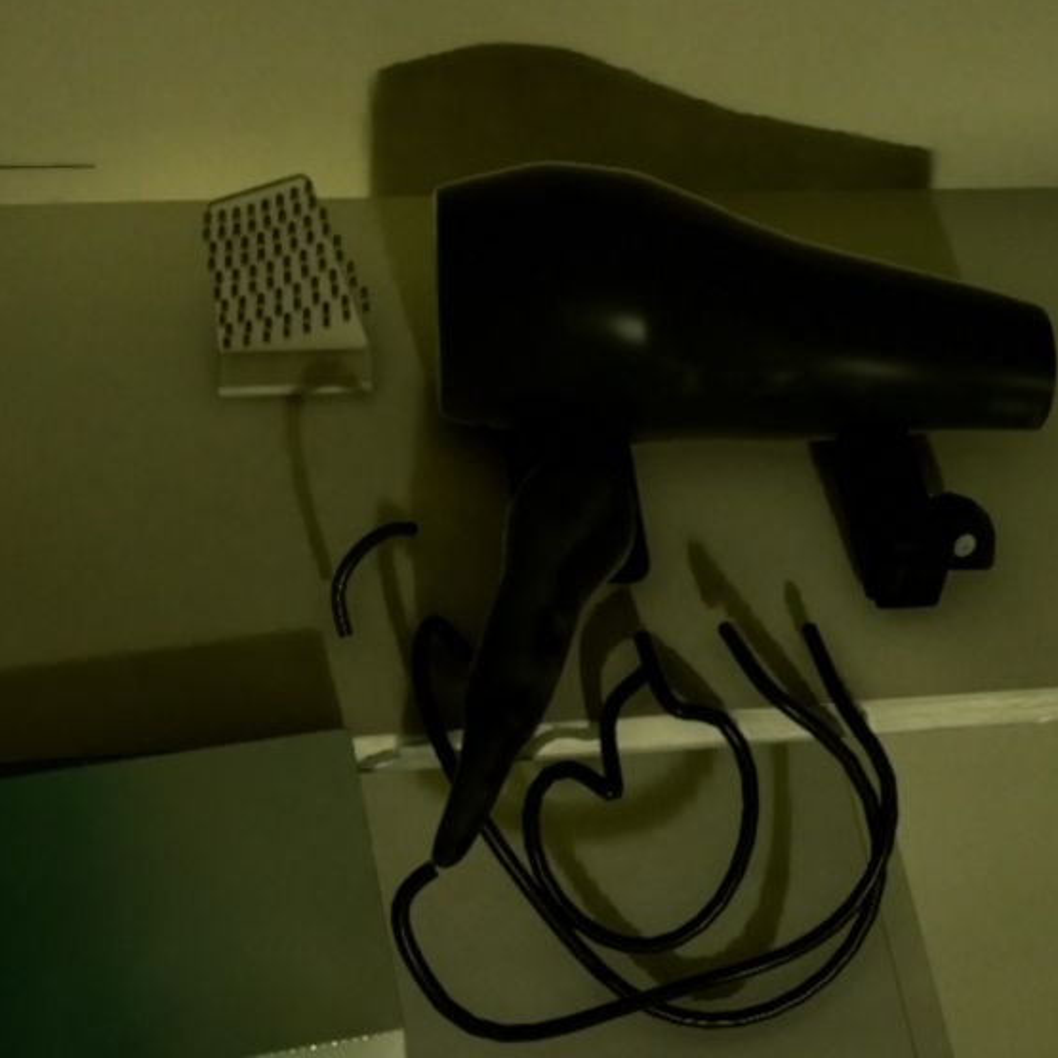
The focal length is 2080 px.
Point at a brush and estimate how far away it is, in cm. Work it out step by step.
Position in the image: (281, 250)
Edges: (213, 294), (356, 280)
Size in the image = √((356 - 213)² + (294 - 280)²) = 144 px
Physical size ≈ 5.2 cm
Depth = focal length × physical size / size in the image = 2080 × 5.2 / 144 = 75.1 cm
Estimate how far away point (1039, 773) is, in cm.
123.0
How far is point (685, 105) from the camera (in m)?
0.857
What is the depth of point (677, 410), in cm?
73.7
